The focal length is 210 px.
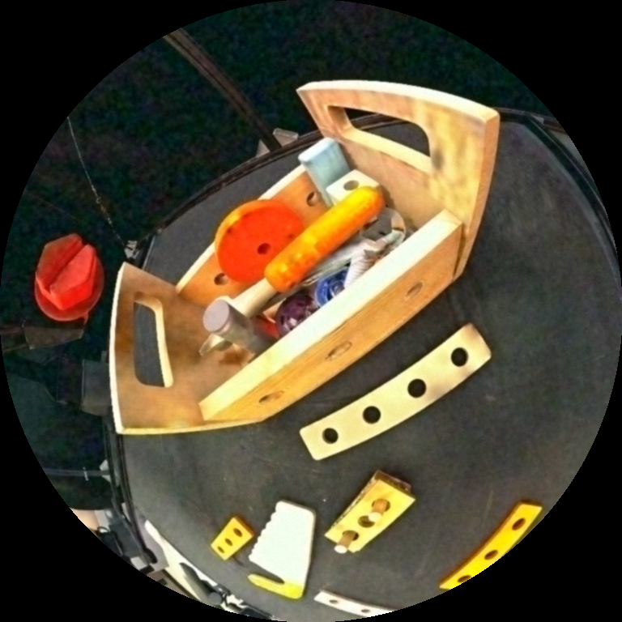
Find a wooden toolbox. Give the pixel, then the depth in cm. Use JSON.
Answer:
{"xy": [193, 391], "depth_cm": 11.8}

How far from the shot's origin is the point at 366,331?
11.5 centimetres

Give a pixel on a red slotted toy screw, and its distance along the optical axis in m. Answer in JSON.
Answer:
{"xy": [74, 293], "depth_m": 0.042}

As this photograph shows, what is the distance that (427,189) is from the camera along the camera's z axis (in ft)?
0.279

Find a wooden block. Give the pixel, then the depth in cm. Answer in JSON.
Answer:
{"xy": [389, 494], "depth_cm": 9.5}

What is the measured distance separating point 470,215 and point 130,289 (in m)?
0.206

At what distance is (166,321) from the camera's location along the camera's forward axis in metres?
0.134

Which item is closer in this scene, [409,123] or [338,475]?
[338,475]

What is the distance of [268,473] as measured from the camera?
15.4cm

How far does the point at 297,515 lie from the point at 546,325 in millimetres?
252

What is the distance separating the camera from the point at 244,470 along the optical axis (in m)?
0.164

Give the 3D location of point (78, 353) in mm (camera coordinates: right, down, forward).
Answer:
(-697, 127, 359)

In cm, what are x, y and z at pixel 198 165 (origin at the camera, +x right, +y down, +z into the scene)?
(-21.8, -28.0, 30.7)

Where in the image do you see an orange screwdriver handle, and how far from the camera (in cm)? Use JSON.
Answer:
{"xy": [342, 219], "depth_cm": 10.7}

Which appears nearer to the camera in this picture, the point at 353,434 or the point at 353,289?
the point at 353,289

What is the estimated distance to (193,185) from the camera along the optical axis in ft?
1.170

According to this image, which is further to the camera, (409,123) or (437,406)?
(409,123)

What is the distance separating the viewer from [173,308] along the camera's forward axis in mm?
149

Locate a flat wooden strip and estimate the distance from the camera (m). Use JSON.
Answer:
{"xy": [398, 399], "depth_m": 0.128}

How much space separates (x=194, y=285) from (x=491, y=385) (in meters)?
0.244

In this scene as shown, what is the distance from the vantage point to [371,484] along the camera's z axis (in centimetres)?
10.7

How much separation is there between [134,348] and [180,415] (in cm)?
38.5
